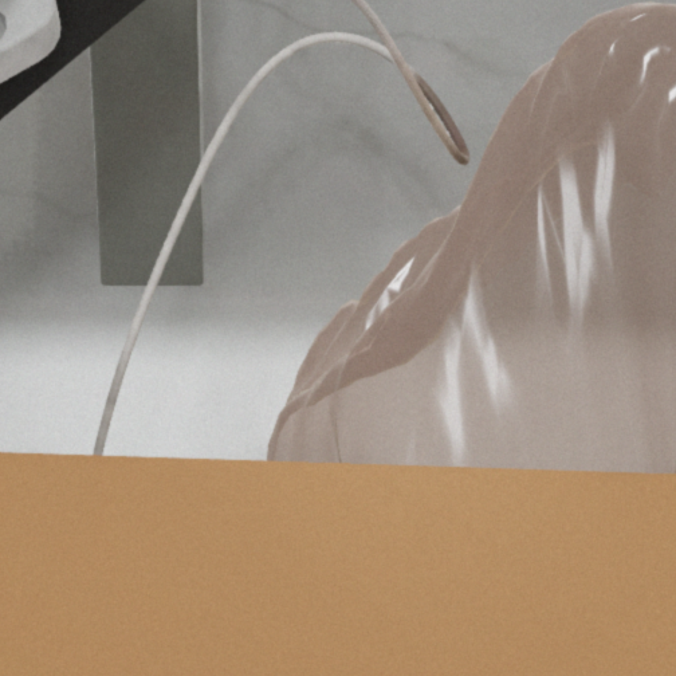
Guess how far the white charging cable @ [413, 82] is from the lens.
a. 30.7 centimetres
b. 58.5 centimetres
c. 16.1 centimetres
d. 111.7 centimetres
d.
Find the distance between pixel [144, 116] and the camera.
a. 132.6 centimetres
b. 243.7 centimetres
a.
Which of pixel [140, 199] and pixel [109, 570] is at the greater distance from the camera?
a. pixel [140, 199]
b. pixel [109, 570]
a.
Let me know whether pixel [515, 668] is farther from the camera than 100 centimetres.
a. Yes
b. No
b.
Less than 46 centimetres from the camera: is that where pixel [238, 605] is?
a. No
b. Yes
a.
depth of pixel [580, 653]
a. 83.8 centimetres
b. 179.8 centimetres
a.
